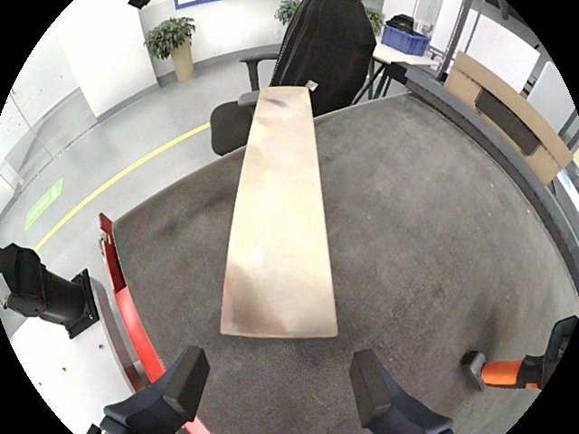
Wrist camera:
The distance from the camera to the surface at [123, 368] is 20.2 cm.
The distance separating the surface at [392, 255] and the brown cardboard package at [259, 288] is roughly 23.4 cm.
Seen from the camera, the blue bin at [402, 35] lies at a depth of 102.3 cm.
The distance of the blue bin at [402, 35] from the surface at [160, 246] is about 192.7 cm.
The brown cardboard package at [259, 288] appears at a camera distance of 9.8 cm.
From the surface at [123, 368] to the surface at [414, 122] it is 82.0 cm.
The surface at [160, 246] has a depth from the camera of 26.2 cm.
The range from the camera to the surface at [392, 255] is 26.9 cm.
